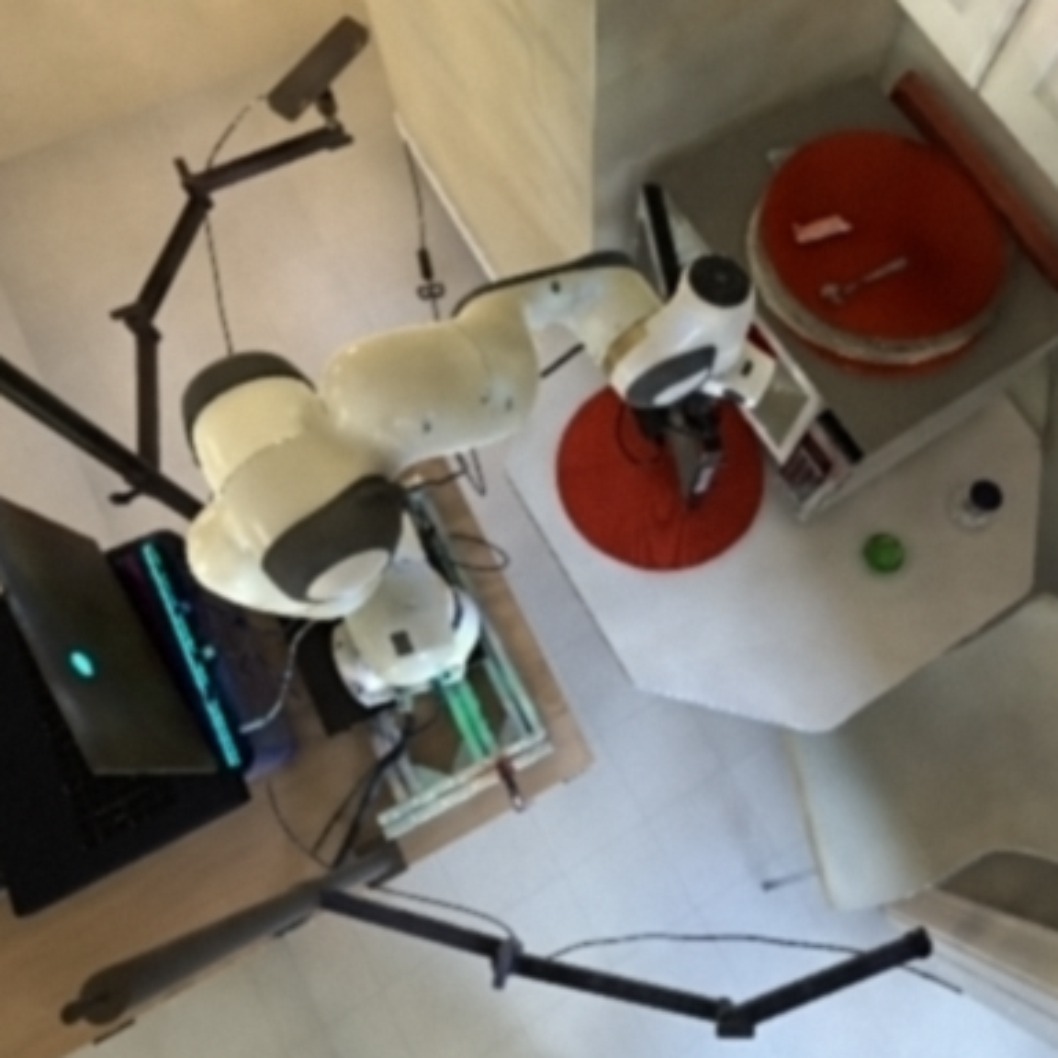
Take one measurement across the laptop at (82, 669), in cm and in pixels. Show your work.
Actual span ≈ 43.7 cm
Edges: (35, 512), (139, 859)
Apparent span = √((139 - 35)² + (859 - 512)²) = 362 px
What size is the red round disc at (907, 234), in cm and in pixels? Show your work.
Actual span ≈ 37.9 cm
Edges: (763, 234), (1002, 234)
Apparent span = 1002 - 763 = 239 px
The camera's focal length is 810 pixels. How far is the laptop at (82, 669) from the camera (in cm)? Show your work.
Distance = focal length × actual span / apparent span = 810 × 43.7 / 362 = 97.8 cm
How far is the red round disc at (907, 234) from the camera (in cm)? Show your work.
Distance = focal length × actual span / apparent span = 810 × 37.9 / 239 = 128.4 cm
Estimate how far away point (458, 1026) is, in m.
1.80
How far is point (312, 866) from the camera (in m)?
1.22
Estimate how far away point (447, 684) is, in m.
1.27
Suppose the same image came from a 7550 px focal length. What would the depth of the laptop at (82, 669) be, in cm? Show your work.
Distance = focal length × actual span / apparent span = 7550 × 43.7 / 362 = 911.4 cm
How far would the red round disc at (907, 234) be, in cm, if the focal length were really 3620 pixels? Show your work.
Distance = focal length × actual span / apparent span = 3620 × 37.9 / 239 = 574.1 cm
